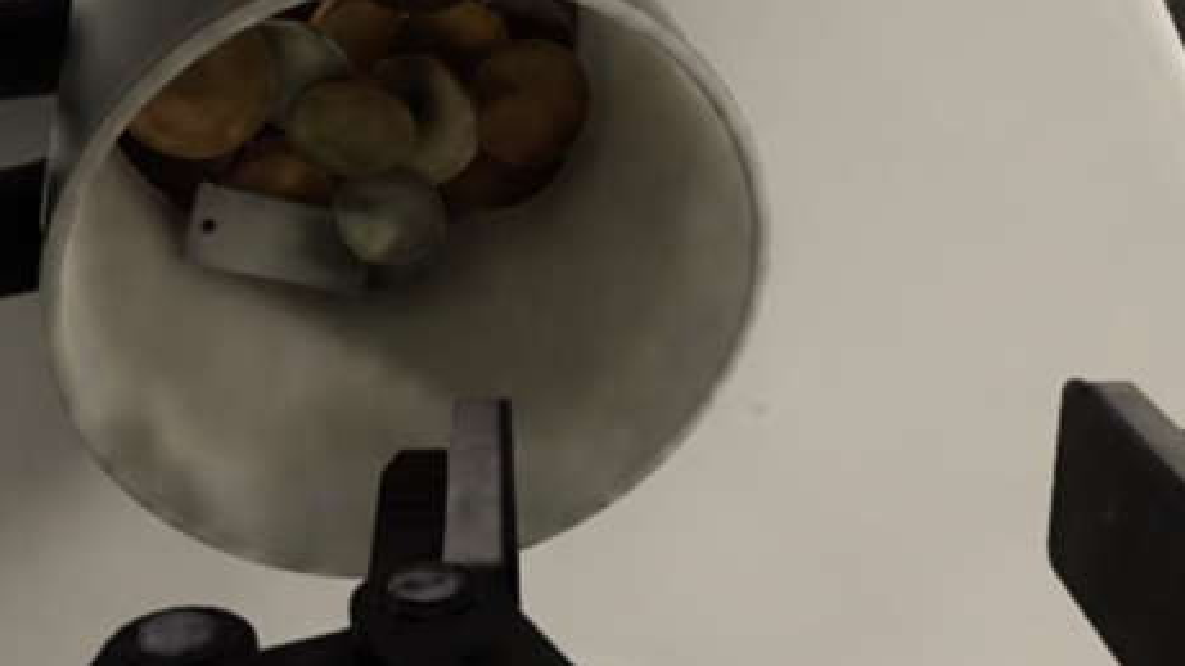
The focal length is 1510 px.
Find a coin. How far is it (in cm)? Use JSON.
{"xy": [435, 117], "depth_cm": 23.8}
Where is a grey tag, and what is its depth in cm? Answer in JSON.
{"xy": [314, 248], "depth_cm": 24.8}
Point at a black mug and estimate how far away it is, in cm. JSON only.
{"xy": [674, 284], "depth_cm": 21.2}
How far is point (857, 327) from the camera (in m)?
0.32
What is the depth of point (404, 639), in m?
0.11
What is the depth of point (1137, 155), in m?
0.31
